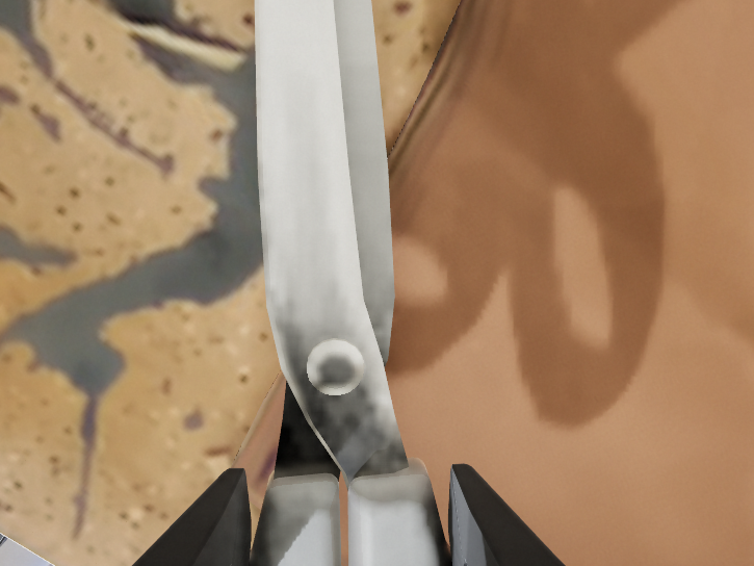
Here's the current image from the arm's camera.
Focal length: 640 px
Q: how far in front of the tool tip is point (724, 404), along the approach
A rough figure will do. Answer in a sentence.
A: In the pointing direction, the distance still to close between the jaws and point (724, 404) is 5 centimetres.
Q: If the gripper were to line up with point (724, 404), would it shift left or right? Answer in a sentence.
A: To bring the tool in line with point (724, 404), nudge it right.
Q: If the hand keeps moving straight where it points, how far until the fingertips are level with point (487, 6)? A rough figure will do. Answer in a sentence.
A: The approach-axis offset between the TCP and point (487, 6) is 7 centimetres.
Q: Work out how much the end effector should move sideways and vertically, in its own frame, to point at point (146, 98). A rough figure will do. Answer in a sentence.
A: The in-plane displacement from the gripper axis to point (146, 98) amounts to 5 centimetres to the left and 5 centimetres up.
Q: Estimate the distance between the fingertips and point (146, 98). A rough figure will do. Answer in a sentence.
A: The straight-line distance between the gripper tips and point (146, 98) is 10 centimetres.
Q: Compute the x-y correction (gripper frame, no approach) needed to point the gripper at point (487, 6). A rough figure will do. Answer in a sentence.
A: The alignment correction needed for point (487, 6) in the gripper frame is 3 centimetres to the right and 7 centimetres up.
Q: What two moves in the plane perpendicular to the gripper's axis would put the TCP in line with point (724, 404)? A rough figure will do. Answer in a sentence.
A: The sideways and vertical offset from the gripper's axis to point (724, 404) is 9 centimetres to the right and 2 centimetres down.
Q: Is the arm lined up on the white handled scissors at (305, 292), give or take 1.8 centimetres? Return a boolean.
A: false
